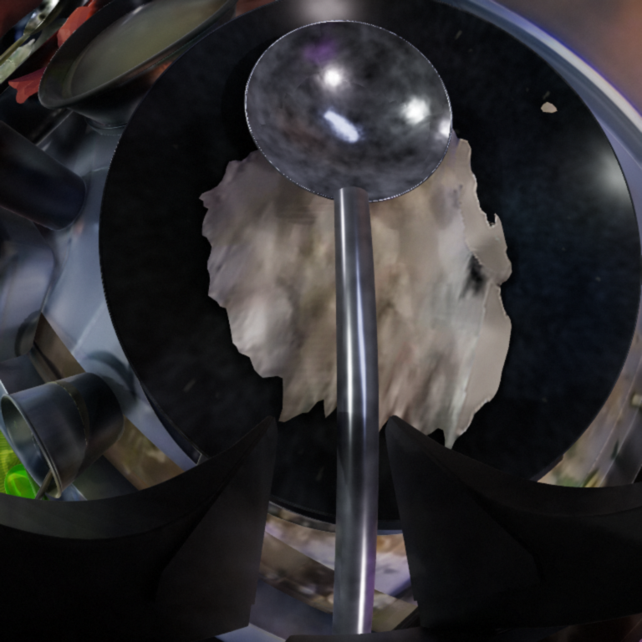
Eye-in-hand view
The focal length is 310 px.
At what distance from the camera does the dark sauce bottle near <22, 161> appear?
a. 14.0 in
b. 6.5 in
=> b
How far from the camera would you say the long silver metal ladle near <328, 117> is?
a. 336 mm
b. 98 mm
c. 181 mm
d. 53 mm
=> c
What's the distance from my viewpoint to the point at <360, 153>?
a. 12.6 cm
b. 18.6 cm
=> b
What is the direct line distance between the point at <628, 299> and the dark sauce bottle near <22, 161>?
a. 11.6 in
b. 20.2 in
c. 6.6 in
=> b
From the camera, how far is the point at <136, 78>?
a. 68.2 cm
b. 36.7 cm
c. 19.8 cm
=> c
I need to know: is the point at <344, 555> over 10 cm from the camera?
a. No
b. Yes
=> b
